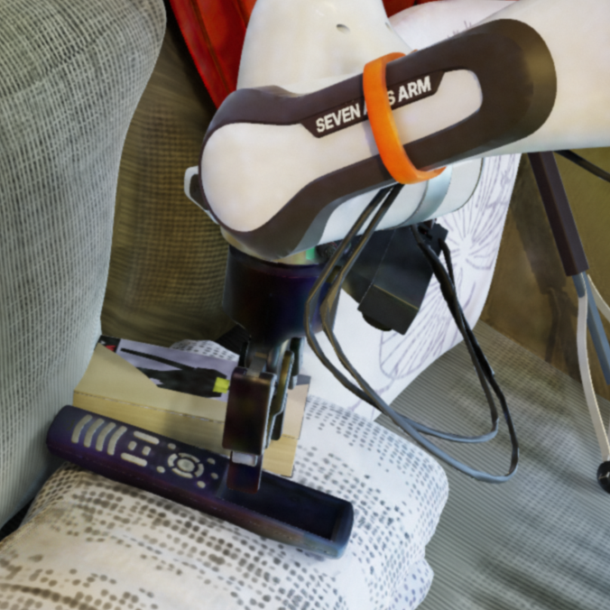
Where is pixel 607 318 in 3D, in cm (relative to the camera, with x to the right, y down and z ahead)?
(30.4, 1.4, 187.8)

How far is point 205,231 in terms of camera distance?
1587 mm

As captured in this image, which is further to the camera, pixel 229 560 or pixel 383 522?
pixel 383 522

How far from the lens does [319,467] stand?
1419 mm

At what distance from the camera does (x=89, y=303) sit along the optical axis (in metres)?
1.37

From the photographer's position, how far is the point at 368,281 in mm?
1188

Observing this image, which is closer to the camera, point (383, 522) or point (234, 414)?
point (234, 414)

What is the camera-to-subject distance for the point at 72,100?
1.31 meters

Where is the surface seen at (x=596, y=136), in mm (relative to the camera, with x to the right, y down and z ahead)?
(147, -85, 949)

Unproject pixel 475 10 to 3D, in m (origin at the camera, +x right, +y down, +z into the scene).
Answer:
(0.150, -0.260, 1.657)

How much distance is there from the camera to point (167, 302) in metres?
1.61

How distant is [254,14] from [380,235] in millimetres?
181

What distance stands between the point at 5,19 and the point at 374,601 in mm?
501

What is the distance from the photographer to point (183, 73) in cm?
151.2

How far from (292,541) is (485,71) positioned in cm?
47.9

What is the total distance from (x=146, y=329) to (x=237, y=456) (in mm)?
376

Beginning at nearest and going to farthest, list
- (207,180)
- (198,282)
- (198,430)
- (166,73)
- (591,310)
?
(207,180), (198,430), (166,73), (198,282), (591,310)

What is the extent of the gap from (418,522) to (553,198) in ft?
1.63

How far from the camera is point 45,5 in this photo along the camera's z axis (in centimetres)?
131.3

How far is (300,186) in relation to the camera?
103.6 cm

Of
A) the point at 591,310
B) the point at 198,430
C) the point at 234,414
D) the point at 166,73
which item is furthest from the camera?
the point at 591,310

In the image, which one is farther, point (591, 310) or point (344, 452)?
point (591, 310)

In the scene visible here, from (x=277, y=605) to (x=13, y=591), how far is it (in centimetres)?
18.2
